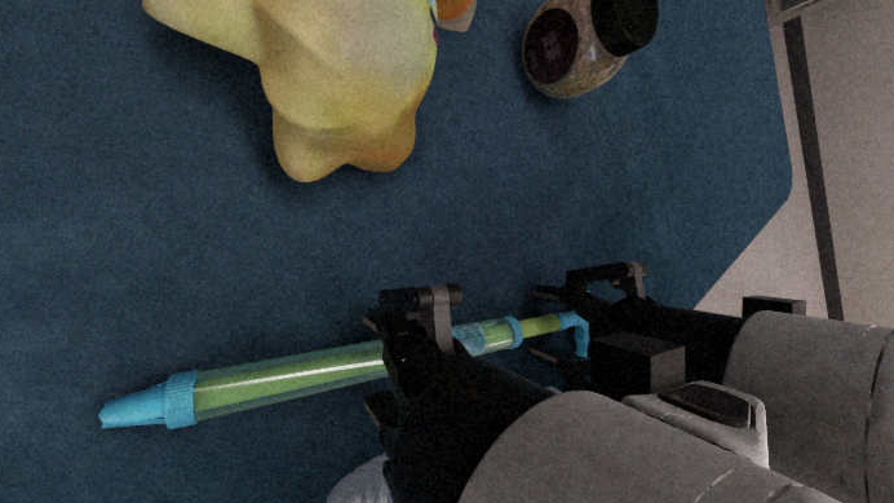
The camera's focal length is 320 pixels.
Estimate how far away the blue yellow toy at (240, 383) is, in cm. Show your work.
Actual size ≈ 2.8 cm
Edges: (237, 364), (246, 409)
Size in pixels = √((246 - 237)² + (409 - 364)²) = 46 px
Distance = focal length · actual size / size in pixels = 320 · 2.8 / 46 = 19.5 cm
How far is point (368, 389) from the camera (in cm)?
26.9
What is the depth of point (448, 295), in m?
0.159
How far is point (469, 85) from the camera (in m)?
0.308
